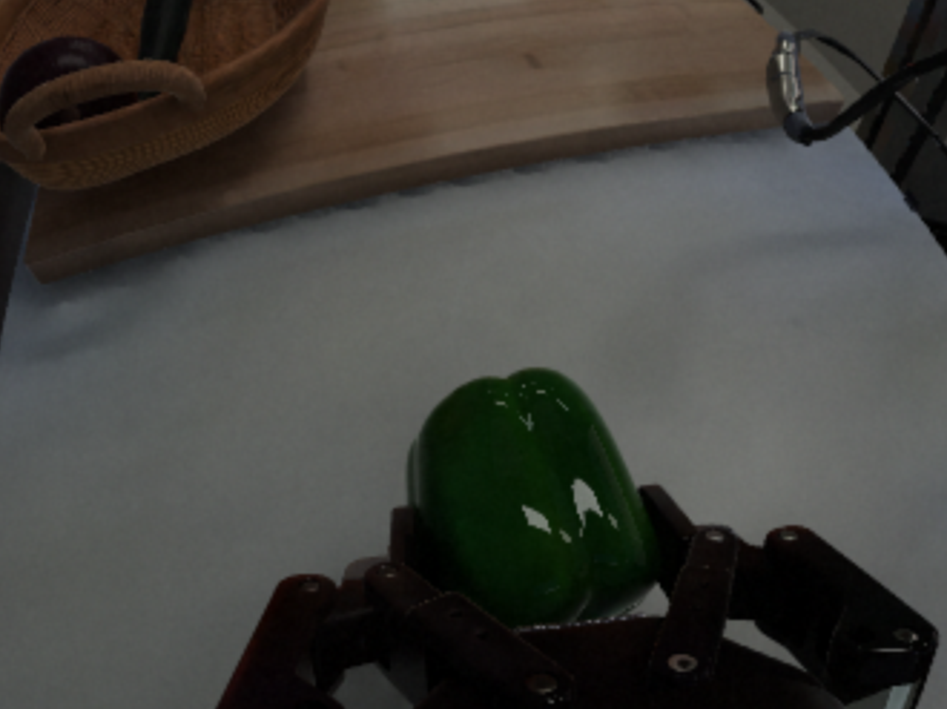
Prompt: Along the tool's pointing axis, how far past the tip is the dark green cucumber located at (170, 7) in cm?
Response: 25.5 cm

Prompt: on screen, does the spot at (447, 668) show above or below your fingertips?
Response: below

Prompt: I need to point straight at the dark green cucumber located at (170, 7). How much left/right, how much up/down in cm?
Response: left: 20.8 cm; up: 25.5 cm

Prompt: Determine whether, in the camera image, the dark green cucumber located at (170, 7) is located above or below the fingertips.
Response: above

